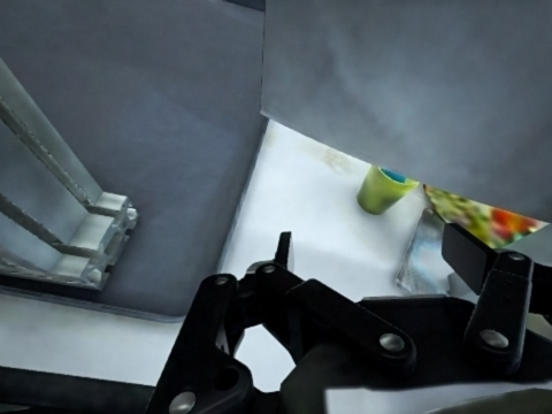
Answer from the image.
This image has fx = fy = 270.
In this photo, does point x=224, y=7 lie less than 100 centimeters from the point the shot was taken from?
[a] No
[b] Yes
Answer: [b] Yes
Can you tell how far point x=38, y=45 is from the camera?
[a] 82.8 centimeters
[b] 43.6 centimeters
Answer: [b] 43.6 centimeters
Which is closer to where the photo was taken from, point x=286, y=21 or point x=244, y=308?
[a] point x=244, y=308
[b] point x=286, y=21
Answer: [a] point x=244, y=308
